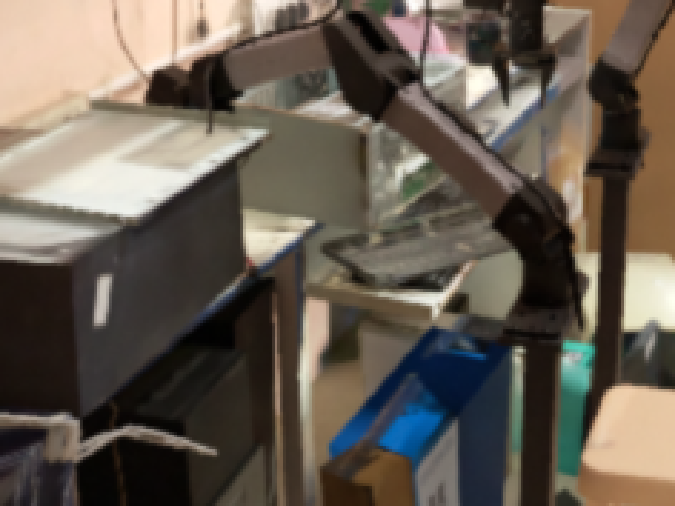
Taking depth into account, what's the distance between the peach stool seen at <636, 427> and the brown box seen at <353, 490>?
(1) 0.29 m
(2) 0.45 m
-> 2
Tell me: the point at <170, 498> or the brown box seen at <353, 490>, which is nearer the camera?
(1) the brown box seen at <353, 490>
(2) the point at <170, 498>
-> 2
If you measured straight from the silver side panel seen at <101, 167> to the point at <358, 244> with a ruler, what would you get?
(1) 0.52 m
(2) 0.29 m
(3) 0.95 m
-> 1
